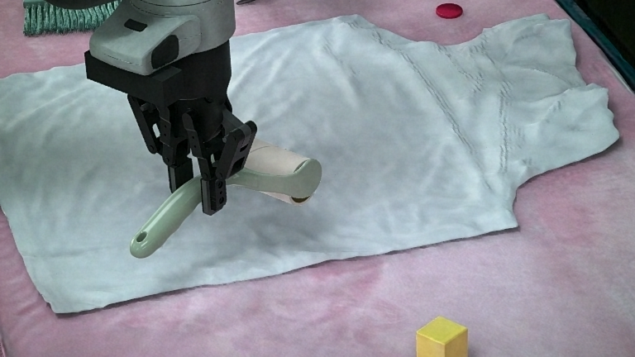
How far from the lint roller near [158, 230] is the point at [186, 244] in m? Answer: ~0.12 m
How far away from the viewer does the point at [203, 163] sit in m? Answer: ~2.20 m
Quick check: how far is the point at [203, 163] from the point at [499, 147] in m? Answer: ~0.37 m
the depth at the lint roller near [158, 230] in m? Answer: ~2.21 m
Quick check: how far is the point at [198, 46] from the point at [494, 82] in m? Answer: ~0.53 m
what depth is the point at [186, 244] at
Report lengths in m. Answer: ~2.32 m
